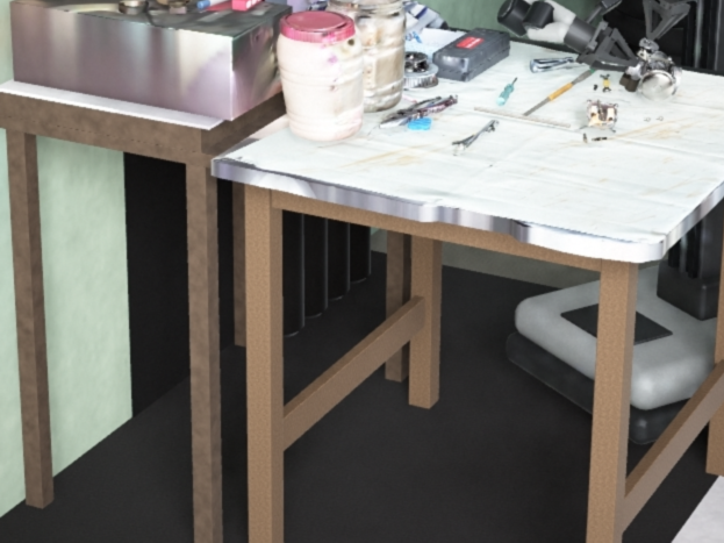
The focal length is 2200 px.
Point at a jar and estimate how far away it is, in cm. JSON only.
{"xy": [316, 69], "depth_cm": 381.6}
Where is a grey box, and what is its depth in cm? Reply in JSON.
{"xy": [220, 68], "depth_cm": 380.5}
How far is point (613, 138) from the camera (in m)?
3.941
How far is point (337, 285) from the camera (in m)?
5.209
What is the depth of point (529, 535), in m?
4.230
